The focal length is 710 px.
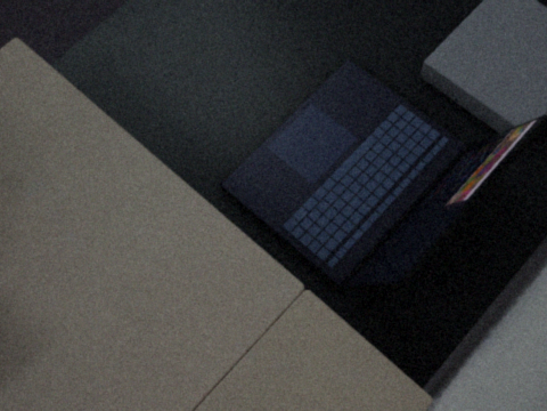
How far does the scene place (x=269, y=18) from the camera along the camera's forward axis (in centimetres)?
122.4

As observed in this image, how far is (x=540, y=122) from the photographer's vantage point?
909 millimetres

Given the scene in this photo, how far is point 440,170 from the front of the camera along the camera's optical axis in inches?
42.77

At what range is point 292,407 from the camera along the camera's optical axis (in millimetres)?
851

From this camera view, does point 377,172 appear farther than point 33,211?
Yes

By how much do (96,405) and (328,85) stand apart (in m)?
0.609

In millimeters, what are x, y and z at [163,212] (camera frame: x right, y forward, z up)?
(-148, 951, -10)

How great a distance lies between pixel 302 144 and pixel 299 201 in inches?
3.82

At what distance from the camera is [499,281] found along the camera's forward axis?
3.401 ft

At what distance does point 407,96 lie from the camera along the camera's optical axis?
1.160 meters

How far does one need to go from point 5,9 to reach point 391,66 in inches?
52.94

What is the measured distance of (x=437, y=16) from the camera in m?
1.220

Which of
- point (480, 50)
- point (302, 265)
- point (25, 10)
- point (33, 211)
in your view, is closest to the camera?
point (33, 211)

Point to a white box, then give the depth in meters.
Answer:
[498,47], 1.139 meters

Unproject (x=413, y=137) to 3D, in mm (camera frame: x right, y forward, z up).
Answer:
(218, 1108, 106)

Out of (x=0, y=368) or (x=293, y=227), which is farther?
(x=293, y=227)

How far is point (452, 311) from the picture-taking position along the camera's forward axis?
40.18 inches

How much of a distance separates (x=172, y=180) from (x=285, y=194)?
0.190m
